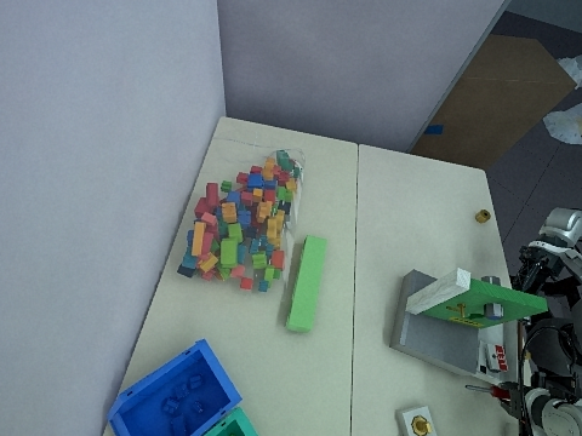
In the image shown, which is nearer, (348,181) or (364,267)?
(364,267)

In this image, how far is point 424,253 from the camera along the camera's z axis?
704 mm

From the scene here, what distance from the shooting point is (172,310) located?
1.938 feet

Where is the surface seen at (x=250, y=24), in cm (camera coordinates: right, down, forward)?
(-8.5, -42.5, 69.6)

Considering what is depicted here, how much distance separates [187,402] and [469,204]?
0.780m

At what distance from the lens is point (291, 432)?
51.5 cm

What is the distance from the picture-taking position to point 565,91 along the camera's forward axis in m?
0.866

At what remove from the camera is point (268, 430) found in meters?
0.514

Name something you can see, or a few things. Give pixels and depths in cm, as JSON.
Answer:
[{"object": "blue bin", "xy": [135, 414], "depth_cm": 50.9}, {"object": "green block", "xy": [298, 319], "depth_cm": 56.2}, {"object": "grey box", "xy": [432, 328], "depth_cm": 56.9}]

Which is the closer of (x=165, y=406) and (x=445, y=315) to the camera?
(x=165, y=406)

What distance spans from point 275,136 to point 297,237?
0.298m

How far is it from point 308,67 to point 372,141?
30.0cm

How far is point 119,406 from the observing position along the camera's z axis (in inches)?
18.08

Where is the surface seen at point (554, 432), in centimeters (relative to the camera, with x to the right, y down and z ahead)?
(34.4, 28.1, 37.0)

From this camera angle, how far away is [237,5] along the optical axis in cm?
66.7

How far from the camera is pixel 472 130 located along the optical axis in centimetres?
97.5

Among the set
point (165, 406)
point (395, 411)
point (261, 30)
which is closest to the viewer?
point (165, 406)

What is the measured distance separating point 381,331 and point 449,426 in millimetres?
199
